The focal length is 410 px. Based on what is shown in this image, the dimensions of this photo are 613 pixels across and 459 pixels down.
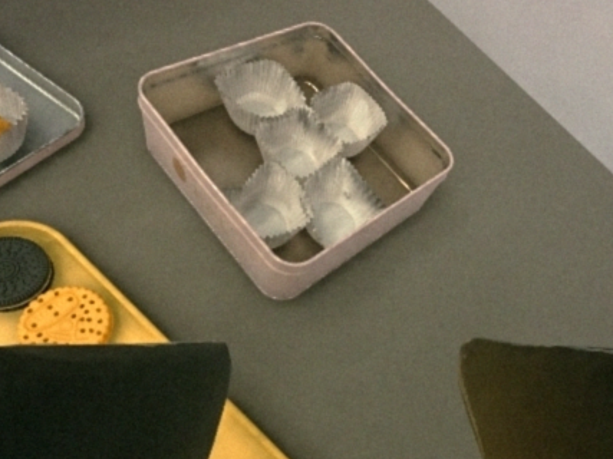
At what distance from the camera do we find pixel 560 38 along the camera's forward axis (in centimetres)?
44.8

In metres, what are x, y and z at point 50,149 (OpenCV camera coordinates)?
(-0.183, -0.055, 0.318)

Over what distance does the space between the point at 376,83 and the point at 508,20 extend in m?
0.24

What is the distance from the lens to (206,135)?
361 millimetres

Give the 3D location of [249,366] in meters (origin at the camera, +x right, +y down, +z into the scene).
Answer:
(-0.038, 0.093, 0.272)

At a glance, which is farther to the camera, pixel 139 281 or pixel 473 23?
pixel 473 23

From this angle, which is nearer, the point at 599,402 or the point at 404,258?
the point at 599,402

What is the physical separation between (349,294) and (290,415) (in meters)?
0.10

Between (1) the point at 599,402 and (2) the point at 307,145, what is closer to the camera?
(1) the point at 599,402

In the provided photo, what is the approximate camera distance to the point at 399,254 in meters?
0.34

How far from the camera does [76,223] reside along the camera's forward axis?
0.986ft

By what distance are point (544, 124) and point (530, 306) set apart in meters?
0.25

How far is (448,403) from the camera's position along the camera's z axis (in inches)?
11.15

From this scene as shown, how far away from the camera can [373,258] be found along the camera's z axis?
333mm

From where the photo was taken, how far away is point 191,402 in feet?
0.26

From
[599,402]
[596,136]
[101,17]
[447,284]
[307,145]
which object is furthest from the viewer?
[596,136]

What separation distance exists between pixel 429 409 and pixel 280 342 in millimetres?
118

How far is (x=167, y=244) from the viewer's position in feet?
1.00

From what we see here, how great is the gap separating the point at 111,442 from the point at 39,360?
0.02m

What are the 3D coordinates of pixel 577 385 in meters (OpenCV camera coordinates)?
(0.036, 0.021, 0.050)

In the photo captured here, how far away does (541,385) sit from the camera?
0.06 metres

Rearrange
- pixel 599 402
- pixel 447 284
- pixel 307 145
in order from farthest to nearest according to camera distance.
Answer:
1. pixel 307 145
2. pixel 447 284
3. pixel 599 402

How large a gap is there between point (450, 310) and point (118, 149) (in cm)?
29.2
